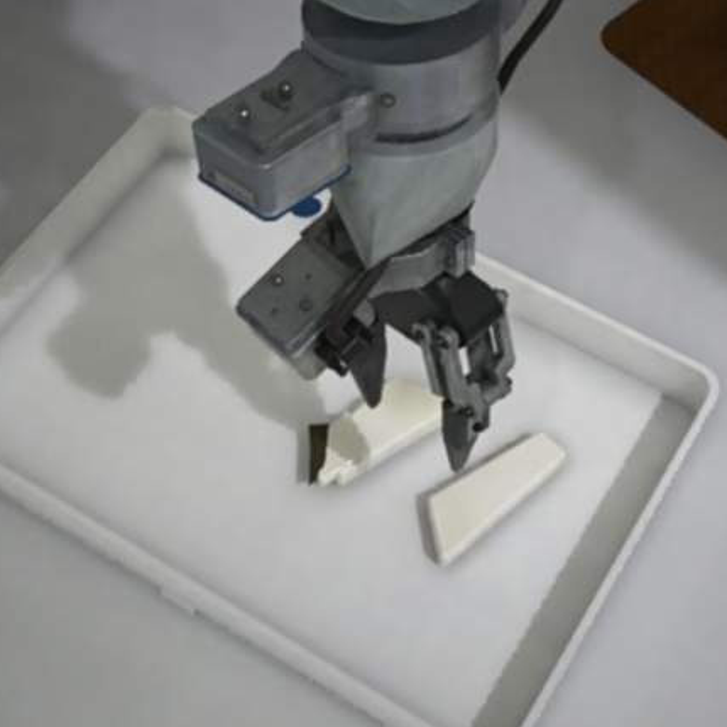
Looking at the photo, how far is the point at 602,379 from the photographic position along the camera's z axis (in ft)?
2.747

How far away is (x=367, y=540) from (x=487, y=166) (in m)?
0.292

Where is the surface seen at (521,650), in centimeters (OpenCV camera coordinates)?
(8.5, 15.4, 75.4)

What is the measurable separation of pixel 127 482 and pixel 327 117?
36.2 cm

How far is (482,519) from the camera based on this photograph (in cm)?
77.6

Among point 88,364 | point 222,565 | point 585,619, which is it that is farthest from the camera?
point 88,364

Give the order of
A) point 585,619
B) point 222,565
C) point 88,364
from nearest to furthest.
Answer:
point 585,619
point 222,565
point 88,364

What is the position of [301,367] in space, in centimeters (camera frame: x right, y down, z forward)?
(-2.5, 0.2, 58.1)

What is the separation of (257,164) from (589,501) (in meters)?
0.379

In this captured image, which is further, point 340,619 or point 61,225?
point 61,225

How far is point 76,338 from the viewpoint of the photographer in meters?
0.860

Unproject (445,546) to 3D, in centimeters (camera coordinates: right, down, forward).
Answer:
(4.5, 10.0, 76.8)

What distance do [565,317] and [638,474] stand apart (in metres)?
0.101

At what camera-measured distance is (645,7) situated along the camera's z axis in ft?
3.276

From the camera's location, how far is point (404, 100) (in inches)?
20.32

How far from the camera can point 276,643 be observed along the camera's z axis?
2.388 ft

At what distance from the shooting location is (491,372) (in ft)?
2.089

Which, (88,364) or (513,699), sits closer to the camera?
(513,699)

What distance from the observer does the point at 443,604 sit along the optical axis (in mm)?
768

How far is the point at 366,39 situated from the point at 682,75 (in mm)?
501

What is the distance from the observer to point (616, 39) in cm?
98.3

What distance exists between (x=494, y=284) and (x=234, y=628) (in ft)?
0.844

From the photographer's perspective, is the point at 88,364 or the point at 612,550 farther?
the point at 88,364
